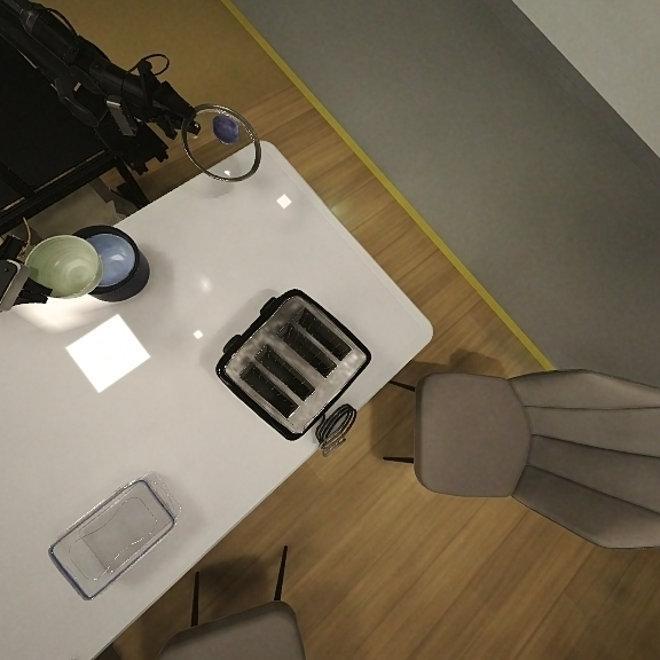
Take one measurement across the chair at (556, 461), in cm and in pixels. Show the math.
True span ≈ 47.5 cm
Edges: (543, 516), (579, 369)
Apparent span = √((579 - 543)² + (516 - 369)²) = 151 px
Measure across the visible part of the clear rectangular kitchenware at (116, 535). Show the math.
True span ≈ 13.7 cm
Edges: (93, 507), (137, 562)
Apparent span = √((137 - 93)² + (562 - 507)²) = 70 px
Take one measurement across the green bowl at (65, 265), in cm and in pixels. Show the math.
True span ≈ 13.5 cm
Edges: (44, 240), (87, 293)
Apparent span = √((87 - 44)² + (293 - 240)²) = 68 px
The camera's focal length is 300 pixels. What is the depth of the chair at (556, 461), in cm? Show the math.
Depth = focal length × true span / apparent span = 300 × 47.5 / 151 = 94.4 cm
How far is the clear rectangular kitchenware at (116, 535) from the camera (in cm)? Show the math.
Depth = focal length × true span / apparent span = 300 × 13.7 / 70 = 58.7 cm
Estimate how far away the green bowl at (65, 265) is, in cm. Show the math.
Depth = focal length × true span / apparent span = 300 × 13.5 / 68 = 59.6 cm
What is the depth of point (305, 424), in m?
0.592
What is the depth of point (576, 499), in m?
0.913
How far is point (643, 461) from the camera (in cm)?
85.5
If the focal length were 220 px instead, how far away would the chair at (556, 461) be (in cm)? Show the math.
Depth = focal length × true span / apparent span = 220 × 47.5 / 151 = 69.2 cm
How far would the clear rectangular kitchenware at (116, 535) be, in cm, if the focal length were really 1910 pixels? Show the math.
Depth = focal length × true span / apparent span = 1910 × 13.7 / 70 = 373.8 cm
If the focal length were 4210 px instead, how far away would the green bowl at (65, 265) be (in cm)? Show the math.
Depth = focal length × true span / apparent span = 4210 × 13.5 / 68 = 835.8 cm
